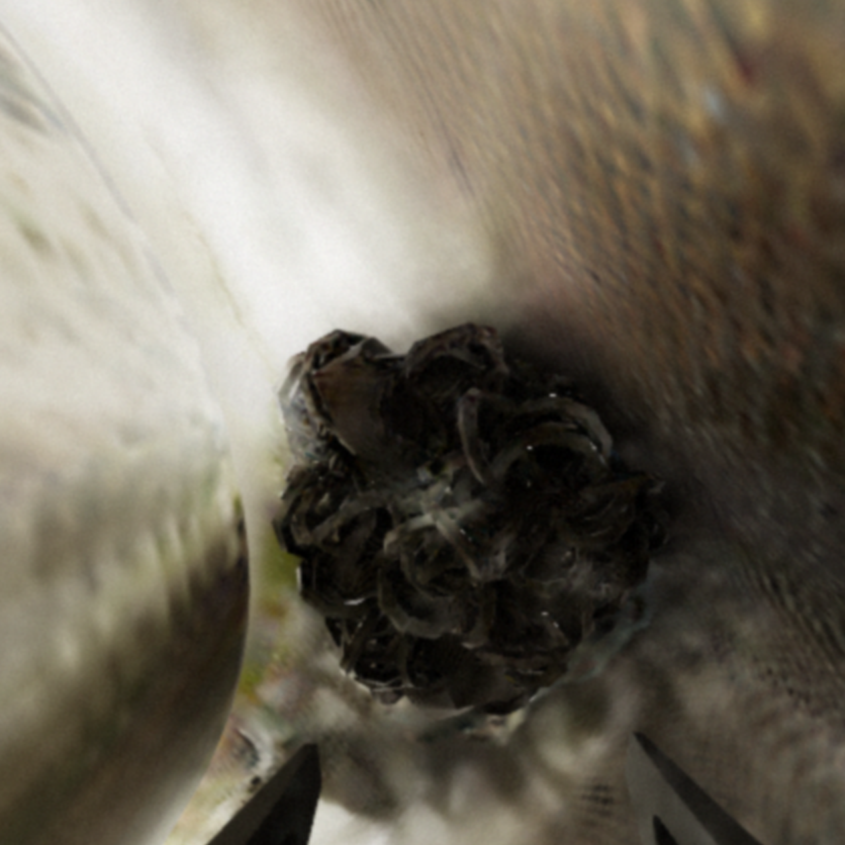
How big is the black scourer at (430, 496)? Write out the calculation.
Actual size ≈ 10.8 cm
Edge pixels: (300, 351), (571, 653)
Size in the image = √((571 − 300)² + (653 − 351)²) = 406 px
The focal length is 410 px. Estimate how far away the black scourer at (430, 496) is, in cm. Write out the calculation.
Depth = focal length × actual size / size in the image = 410 × 10.8 / 406 = 10.9 cm
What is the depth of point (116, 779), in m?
0.071
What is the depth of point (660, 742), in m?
0.140
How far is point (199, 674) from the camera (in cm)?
9.3
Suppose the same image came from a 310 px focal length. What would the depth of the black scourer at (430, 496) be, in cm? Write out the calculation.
Depth = focal length × actual size / size in the image = 310 × 10.8 / 406 = 8.2 cm
